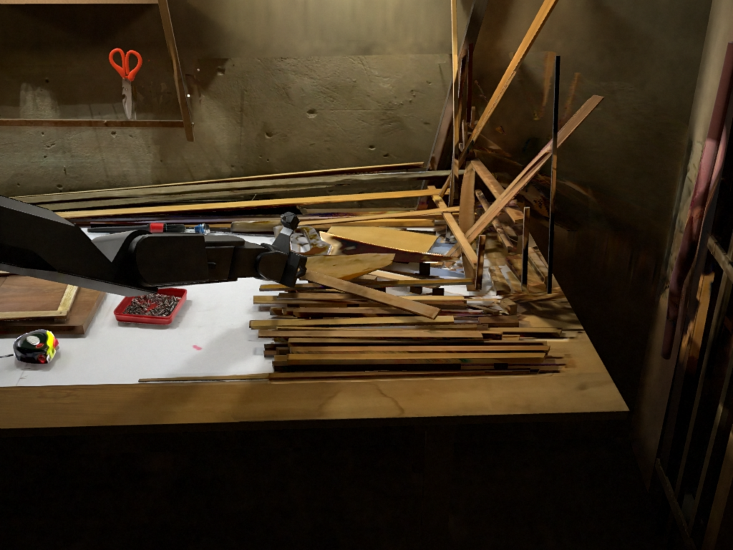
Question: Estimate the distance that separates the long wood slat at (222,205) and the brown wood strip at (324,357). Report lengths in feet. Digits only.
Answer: 2.2

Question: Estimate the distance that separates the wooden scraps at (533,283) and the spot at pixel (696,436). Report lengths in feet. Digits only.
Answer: 1.9

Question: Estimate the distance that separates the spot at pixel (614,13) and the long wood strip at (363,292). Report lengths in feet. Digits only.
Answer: 3.0

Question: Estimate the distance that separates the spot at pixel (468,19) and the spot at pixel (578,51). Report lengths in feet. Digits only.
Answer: 0.9

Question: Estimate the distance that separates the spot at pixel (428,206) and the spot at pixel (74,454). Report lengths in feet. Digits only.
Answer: 4.1

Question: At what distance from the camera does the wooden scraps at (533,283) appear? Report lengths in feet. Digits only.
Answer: 6.0

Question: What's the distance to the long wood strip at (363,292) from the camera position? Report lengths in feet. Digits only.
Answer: 5.7

